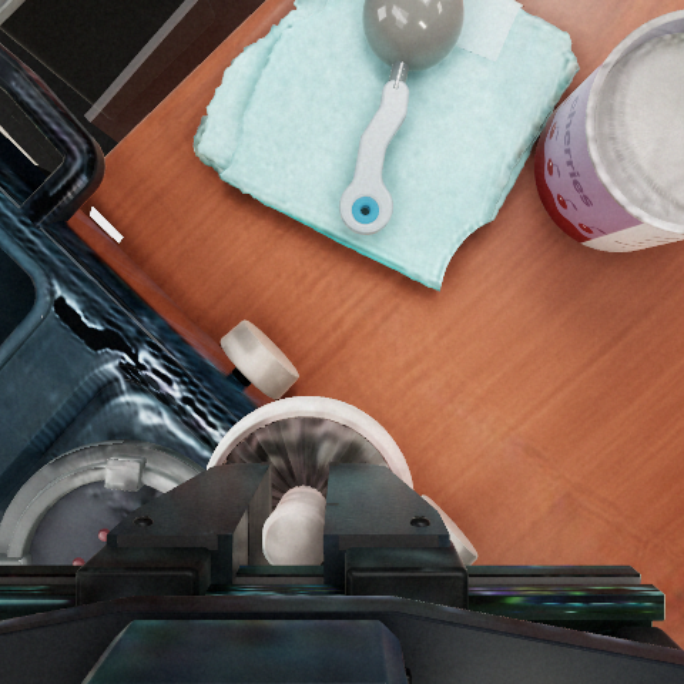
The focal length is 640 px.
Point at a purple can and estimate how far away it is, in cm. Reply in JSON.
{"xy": [569, 203], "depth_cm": 21.9}
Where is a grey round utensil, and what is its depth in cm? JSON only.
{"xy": [426, 27], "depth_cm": 21.2}
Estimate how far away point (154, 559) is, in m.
0.080
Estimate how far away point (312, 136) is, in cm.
23.3
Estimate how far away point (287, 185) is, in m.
0.233
